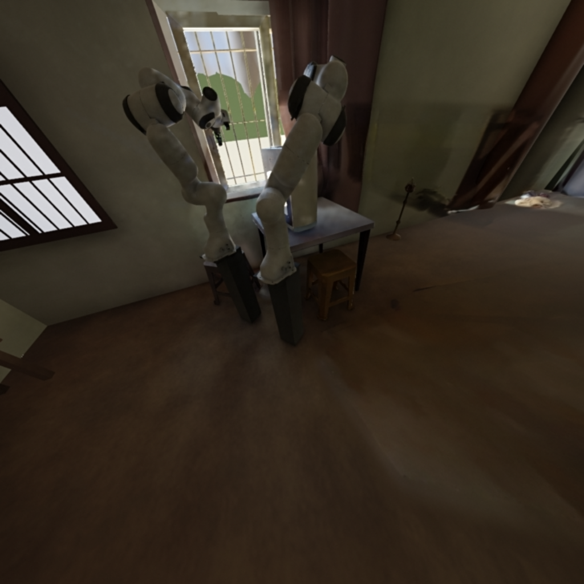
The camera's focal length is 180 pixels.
**Can you estimate how far the grey stool @ [209, 266] is from the yellow-orange stool @ [326, 264]? [cm]**
99.2 centimetres.

**distance point [337, 28] and point [284, 37]
[cm]**
35.0 centimetres.

**How much distance separates the camera from the grey stool @ [209, 266]? [cm]**
150.8 centimetres.

**Is the yellow-orange stool @ [326, 264] nearer than 110 centimetres to the camera or not? (Y/N)**
N.

**From the viewpoint of this shot, is point [284, 37] under 300 centimetres away? (Y/N)**
Y.

**How far back from the lens is point [291, 29]? [cm]**
114.0 centimetres.

**What's the depth of point [32, 120] in this frame? [cm]**
104.1 centimetres.

**Does the gap between the lens and point [264, 37] exceed 260 centimetres? (Y/N)**
N.

